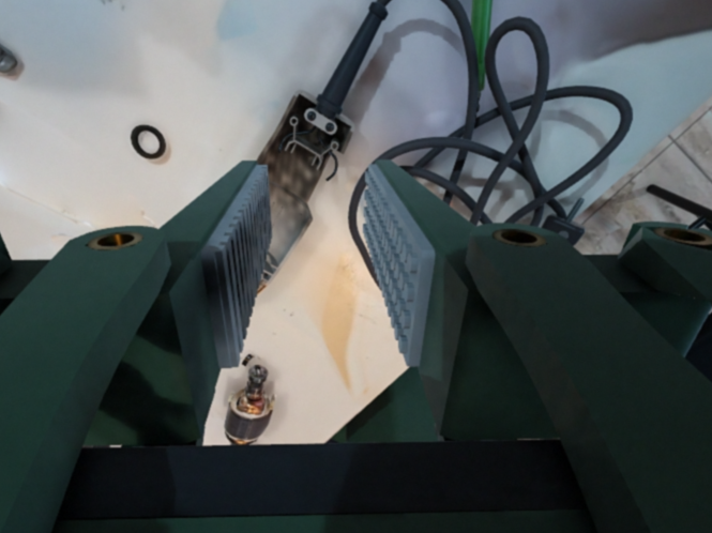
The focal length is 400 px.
Of the dark grey power cord seen at (556, 221) and the motor armature, the more distant from the viewpoint is the motor armature.
The image puts the black rubber ring at a depth of 0.270 meters.
Side to side, the width of the black rubber ring is about 0.023 meters.
